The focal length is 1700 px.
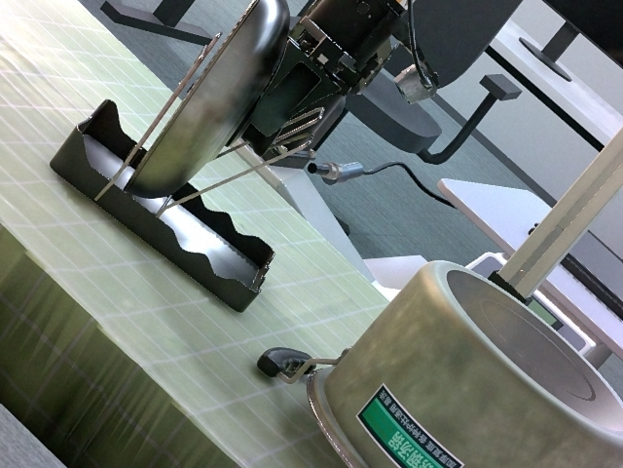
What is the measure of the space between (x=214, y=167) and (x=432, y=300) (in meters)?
0.525

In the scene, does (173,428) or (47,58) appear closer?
(173,428)

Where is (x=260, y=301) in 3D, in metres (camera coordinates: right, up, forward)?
(-0.043, -0.056, 1.421)

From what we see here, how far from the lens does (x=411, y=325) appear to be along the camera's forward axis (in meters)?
1.186

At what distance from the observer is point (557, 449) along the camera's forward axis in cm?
114.9

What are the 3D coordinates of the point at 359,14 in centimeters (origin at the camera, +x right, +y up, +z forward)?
(3.8, 17.4, 135.1)

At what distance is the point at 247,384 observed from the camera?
124.9 cm

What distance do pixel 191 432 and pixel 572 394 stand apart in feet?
0.895

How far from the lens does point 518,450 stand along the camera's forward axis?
1147 millimetres

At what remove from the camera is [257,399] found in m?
1.238

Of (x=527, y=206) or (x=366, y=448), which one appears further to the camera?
(x=527, y=206)

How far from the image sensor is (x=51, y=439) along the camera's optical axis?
1163 millimetres

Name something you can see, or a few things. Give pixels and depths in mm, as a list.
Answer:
- dark grey rack (232,281): 1352 mm
- silver pot lid (241,58): 1297 mm

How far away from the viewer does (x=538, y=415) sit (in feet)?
3.737

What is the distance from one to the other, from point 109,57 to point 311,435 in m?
0.620

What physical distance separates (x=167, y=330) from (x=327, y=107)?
0.580 m

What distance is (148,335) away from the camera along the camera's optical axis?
120.1 centimetres

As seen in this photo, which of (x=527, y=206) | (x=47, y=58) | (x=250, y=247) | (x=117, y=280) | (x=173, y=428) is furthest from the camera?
(x=527, y=206)
